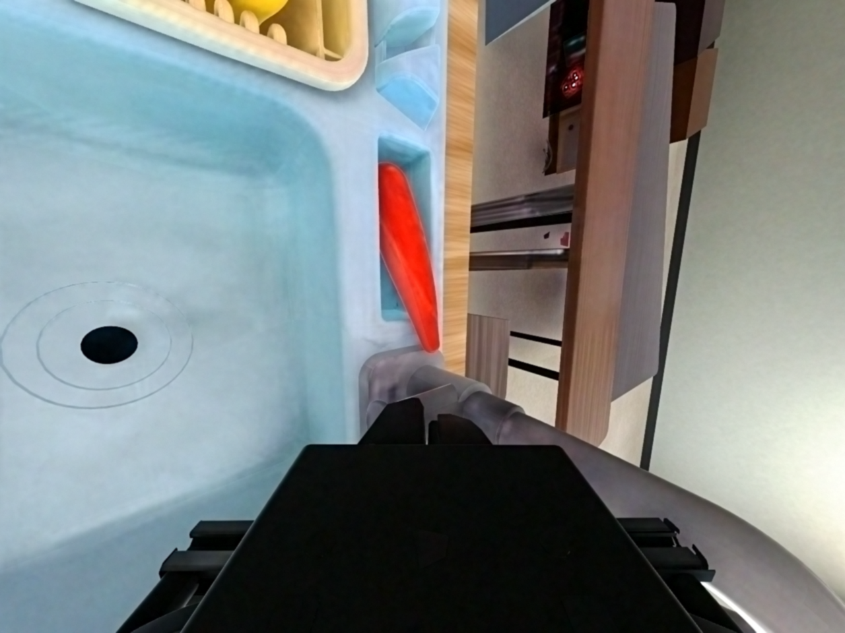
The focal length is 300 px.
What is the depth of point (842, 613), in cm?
6.4
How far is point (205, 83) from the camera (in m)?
0.105
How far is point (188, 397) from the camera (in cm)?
15.8
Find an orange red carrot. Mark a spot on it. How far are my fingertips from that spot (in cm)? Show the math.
Where the fingertips would meet: pixel (426, 438), depth ≈ 10.0 cm
Orange red carrot: pixel (420, 295), depth ≈ 15.7 cm
Forward = object depth - fingertip depth = 15.7 - 10.0 = 5.7 cm
Right of the fingertips ≈ -0.3 cm
Down from the fingertips ≈ -5.2 cm
Distance = sqrt(forward^2 + right^2 + down^2) = sqrt(5.7^2 + (-0.3)^2 + (-5.2)^2) = 7.7 cm
